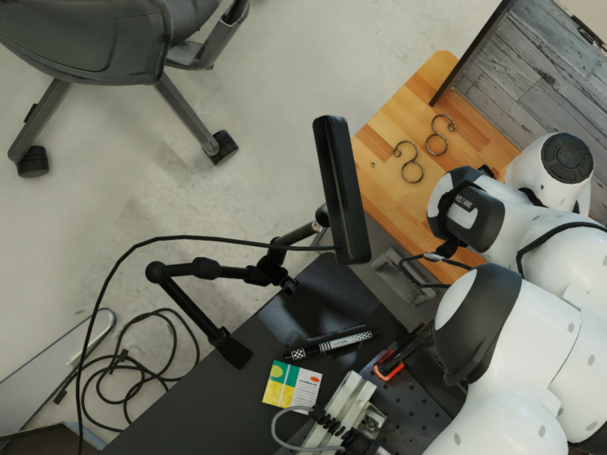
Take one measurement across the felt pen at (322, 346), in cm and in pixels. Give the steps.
Physical size ≈ 13.8 cm
Edge pixels: (283, 358), (378, 331)
Size in pixels = √((378 - 283)² + (358 - 331)²) = 99 px
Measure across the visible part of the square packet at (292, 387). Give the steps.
Physical size ≈ 7.0 cm
Edge pixels: (268, 380), (317, 395)
Size in pixels = √((317 - 268)² + (395 - 380)²) = 51 px
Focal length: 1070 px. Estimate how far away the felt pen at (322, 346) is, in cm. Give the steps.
Distance = focal length × physical size / size in pixels = 1070 × 13.8 / 99 = 149.2 cm
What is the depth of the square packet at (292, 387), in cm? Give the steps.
Distance = focal length × physical size / size in pixels = 1070 × 7.0 / 51 = 146.9 cm
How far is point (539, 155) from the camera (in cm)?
131.0
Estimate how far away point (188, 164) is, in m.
2.253
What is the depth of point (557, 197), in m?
1.308
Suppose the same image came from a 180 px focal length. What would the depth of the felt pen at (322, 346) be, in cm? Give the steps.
Distance = focal length × physical size / size in pixels = 180 × 13.8 / 99 = 25.1 cm
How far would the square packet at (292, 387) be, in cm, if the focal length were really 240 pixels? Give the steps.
Distance = focal length × physical size / size in pixels = 240 × 7.0 / 51 = 32.9 cm
